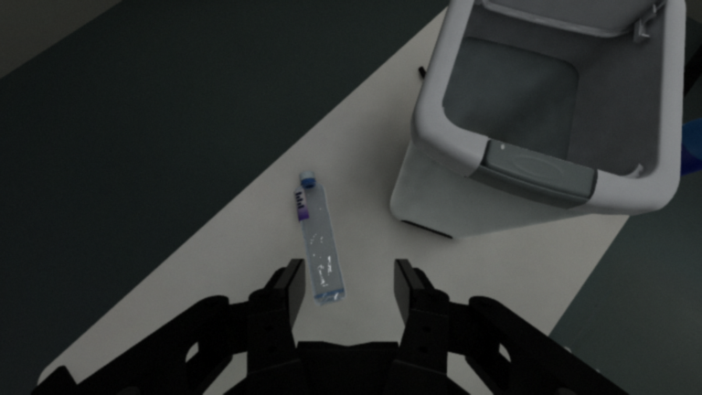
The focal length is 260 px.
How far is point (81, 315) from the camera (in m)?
1.185
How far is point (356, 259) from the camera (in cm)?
49.1
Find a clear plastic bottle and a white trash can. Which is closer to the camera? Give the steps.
Clear plastic bottle: pixel (310, 208), depth ≈ 46.9 cm
White trash can: pixel (608, 97), depth ≈ 25.2 cm
Comparison: 25.2 < 46.9
Closer to the camera: white trash can
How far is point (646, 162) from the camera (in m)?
0.191
